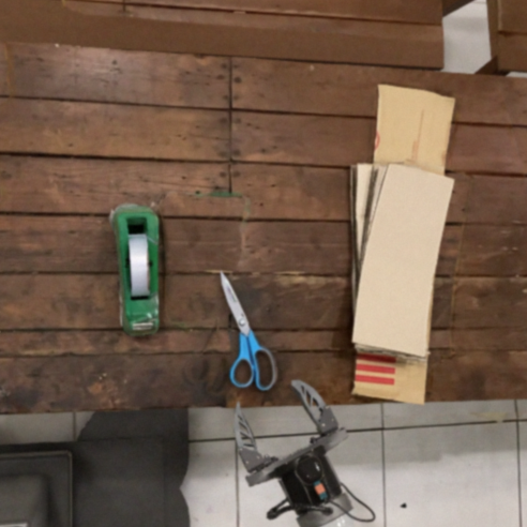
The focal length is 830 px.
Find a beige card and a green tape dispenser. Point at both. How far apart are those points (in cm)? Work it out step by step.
Beige card: pixel (408, 283), depth ≈ 142.4 cm
Green tape dispenser: pixel (132, 223), depth ≈ 133.7 cm
Gap across the image ≈ 46.7 cm
Depth gap = 142.4 − 133.7 = 8.7 cm
Distance = √(gap across the image² + depth gap²) = √(46.7² + 8.7²) = 47.5 cm
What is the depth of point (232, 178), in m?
1.424
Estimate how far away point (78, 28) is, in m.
1.683
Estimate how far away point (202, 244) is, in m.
1.403
